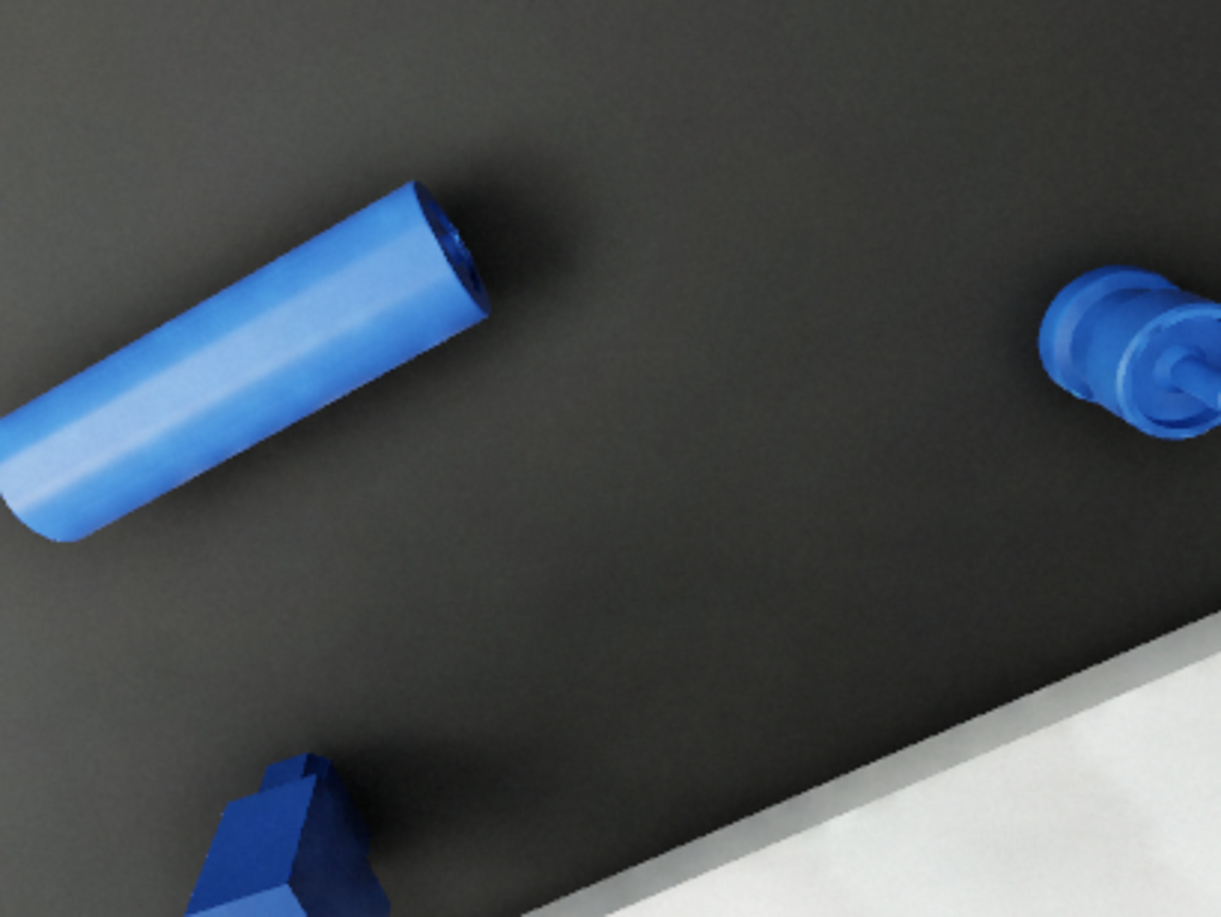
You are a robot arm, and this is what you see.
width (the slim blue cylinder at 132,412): 1.4 centimetres
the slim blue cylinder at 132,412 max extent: 5.1 centimetres
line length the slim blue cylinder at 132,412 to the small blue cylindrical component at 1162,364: 9.6 centimetres
